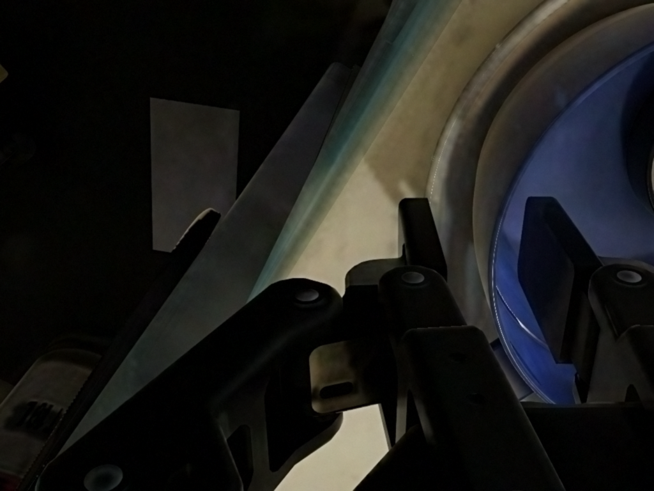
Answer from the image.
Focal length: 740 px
Operator: Say the move that gets the fingers lined up with the surface at (428, 194).
Robot: You'd go 1.0 centimeters to the left and 0.7 centimeters up.
Operator: What is the forward (approach-axis) distance from the jaw tips to the surface at (428, 194)?
Robot: 0.7 centimeters more.
Operator: Looking at this photo, what's the depth of the surface at (421, 190)?
Robot: The surface at (421, 190) sits about 23.1 centimeters away.
